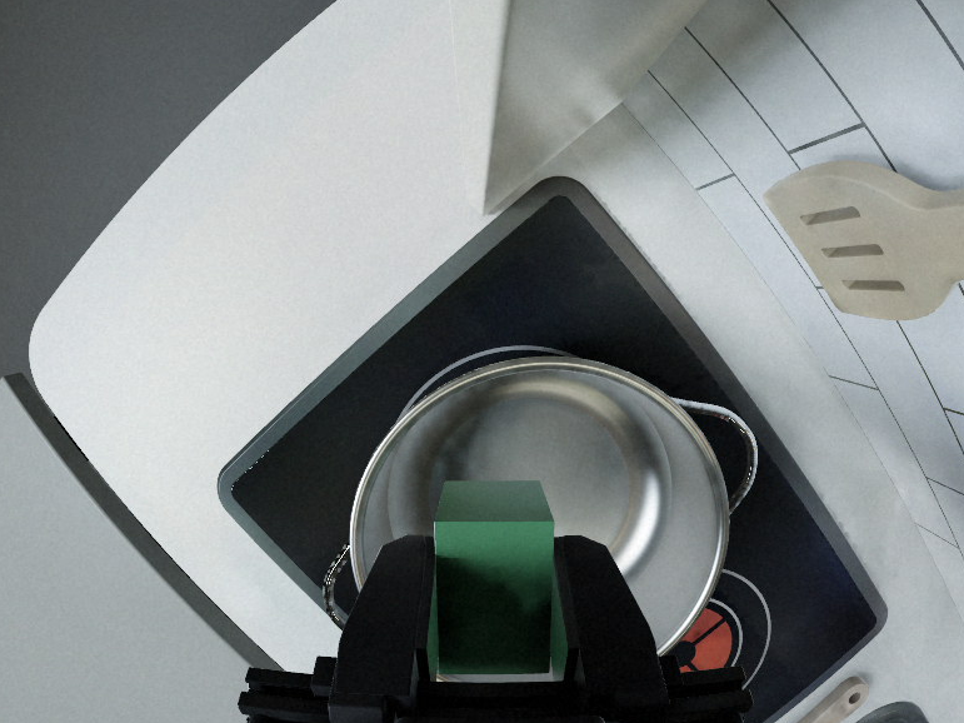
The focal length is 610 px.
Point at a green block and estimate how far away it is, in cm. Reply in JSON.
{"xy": [514, 632], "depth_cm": 13.0}
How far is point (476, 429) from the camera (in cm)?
22.9
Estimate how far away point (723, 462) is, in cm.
23.5
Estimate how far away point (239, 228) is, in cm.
22.2
